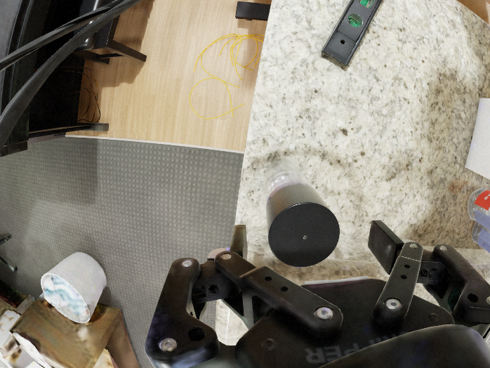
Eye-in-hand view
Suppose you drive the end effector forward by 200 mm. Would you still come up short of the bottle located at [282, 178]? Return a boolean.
False
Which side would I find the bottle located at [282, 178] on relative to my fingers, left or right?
Left.
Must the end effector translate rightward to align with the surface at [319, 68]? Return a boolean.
True
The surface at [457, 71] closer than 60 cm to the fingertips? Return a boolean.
True
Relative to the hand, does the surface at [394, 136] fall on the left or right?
Right.
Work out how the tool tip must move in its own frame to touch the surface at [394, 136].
0.16 m right, then 0.06 m up, then 0.17 m forward.
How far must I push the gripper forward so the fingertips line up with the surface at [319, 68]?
0.17 m.
